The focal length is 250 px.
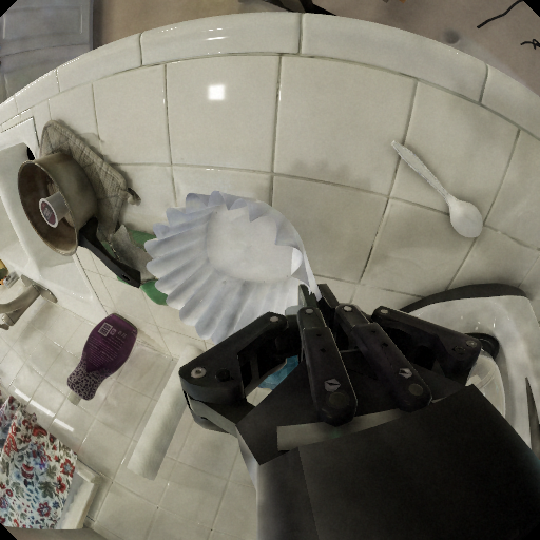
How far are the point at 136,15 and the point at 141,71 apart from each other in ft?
4.264

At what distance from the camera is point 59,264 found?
0.624 meters

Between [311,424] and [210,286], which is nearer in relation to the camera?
[311,424]

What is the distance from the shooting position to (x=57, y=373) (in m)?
0.477

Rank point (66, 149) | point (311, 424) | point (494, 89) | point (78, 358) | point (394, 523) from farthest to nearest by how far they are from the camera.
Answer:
1. point (78, 358)
2. point (66, 149)
3. point (494, 89)
4. point (311, 424)
5. point (394, 523)

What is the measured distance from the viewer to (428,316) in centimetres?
25.3

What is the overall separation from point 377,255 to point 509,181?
0.167m

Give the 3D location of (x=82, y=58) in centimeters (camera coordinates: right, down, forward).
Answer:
(-21.8, -24.6, 16.4)

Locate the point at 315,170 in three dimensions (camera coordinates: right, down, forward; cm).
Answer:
(4.1, -9.0, 21.5)

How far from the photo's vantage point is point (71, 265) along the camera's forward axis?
624 mm

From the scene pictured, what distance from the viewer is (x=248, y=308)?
219mm

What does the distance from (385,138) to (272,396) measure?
0.677ft

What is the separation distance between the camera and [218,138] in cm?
21.5

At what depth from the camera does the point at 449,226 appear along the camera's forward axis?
20.8cm

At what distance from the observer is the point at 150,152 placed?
0.238 meters

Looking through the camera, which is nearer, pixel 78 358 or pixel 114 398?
pixel 114 398

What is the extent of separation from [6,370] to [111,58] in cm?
86.5
